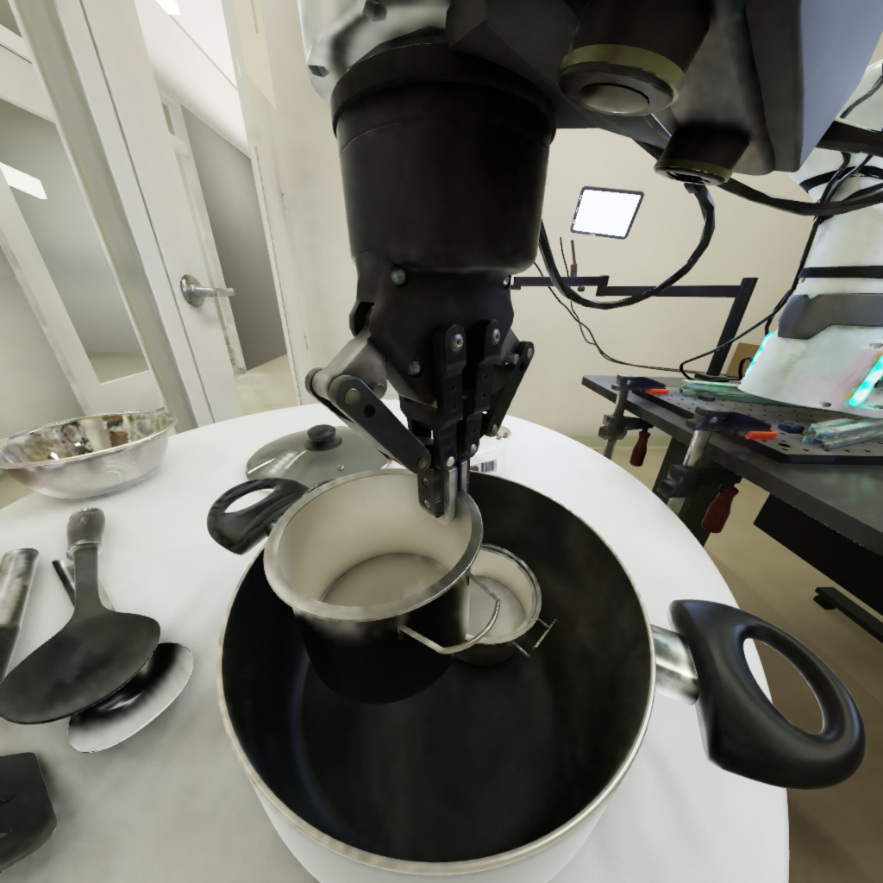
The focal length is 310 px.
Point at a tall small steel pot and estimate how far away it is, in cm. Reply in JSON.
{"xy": [357, 555], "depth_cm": 20.5}
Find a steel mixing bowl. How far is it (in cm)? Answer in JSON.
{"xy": [94, 442], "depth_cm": 50.3}
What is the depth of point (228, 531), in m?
0.224
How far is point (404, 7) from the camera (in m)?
0.072
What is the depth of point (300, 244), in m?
1.640
